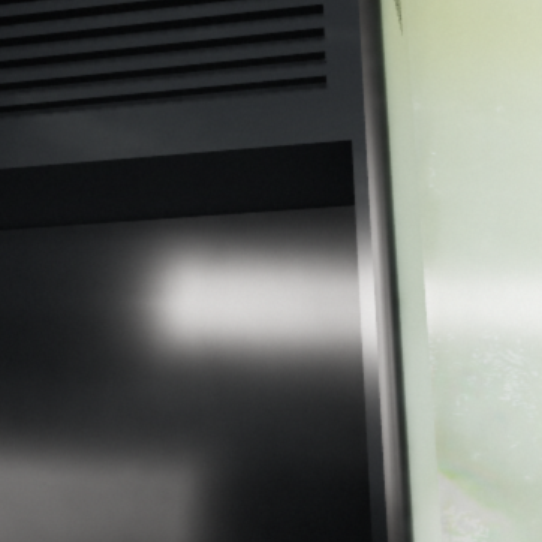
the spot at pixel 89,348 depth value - 27.8 centimetres
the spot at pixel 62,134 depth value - 17.2 centimetres
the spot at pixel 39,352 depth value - 28.3 centimetres
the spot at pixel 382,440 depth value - 14.9 centimetres
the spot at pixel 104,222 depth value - 27.7 centimetres
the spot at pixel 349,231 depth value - 25.5 centimetres
